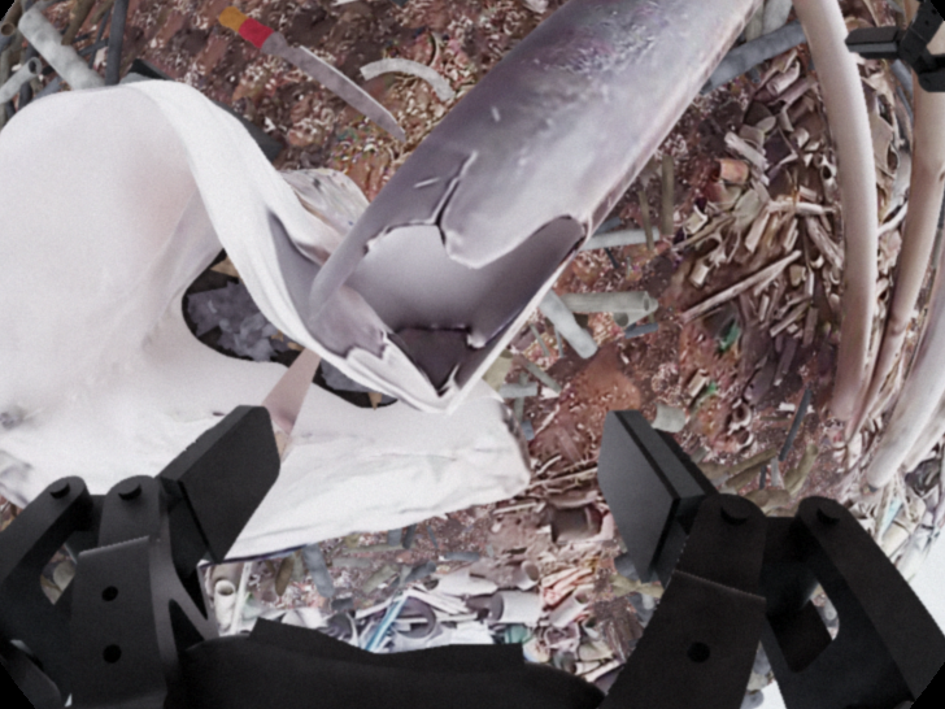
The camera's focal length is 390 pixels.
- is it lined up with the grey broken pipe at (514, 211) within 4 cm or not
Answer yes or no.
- no
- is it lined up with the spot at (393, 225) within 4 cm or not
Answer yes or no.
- no
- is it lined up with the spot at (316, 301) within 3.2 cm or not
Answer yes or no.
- no
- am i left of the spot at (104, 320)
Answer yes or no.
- no
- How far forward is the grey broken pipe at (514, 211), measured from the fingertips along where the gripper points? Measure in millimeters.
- Along the gripper's pointing direction, the grey broken pipe at (514, 211) lies ahead of the fingertips by 94 mm.
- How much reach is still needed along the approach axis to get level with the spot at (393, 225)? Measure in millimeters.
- Depth-wise, along the approach, the spot at (393, 225) lies in front of the fingers by 97 mm.
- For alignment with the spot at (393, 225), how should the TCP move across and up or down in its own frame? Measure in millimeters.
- In the tool frame, pointing the fingers straight at the spot at (393, 225) calls for a shift of 27 mm left and 53 mm up.
